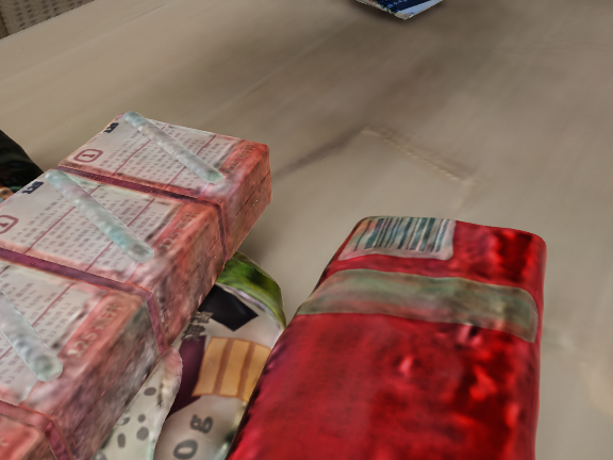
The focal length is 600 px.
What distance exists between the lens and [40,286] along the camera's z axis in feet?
0.64

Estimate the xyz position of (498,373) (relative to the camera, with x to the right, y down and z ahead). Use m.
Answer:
(0.059, 0.044, 0.185)

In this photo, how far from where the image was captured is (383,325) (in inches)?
7.69

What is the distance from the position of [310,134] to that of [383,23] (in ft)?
0.69

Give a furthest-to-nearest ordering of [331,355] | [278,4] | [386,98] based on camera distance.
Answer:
1. [278,4]
2. [386,98]
3. [331,355]

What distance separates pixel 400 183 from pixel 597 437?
0.594ft

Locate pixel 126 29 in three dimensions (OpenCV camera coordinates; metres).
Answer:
(-0.175, -0.194, 0.571)

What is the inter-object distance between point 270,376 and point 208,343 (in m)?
0.05

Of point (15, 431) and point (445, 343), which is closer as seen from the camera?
point (15, 431)

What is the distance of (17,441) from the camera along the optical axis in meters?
0.15

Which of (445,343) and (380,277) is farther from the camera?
(380,277)

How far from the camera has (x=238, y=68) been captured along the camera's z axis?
1.640ft

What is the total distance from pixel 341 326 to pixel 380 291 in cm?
2.0

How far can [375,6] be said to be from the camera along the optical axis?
0.58 m

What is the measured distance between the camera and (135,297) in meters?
0.19

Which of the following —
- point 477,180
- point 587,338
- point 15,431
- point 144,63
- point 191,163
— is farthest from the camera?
point 144,63

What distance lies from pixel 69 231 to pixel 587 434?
21.6cm

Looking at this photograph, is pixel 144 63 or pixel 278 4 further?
pixel 278 4

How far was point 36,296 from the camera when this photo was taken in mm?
192

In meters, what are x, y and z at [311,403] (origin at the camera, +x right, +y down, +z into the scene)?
(0.001, 0.050, 0.174)

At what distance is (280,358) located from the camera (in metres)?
0.19

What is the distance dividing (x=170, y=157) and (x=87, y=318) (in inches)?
3.75

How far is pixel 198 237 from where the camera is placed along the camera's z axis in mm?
219
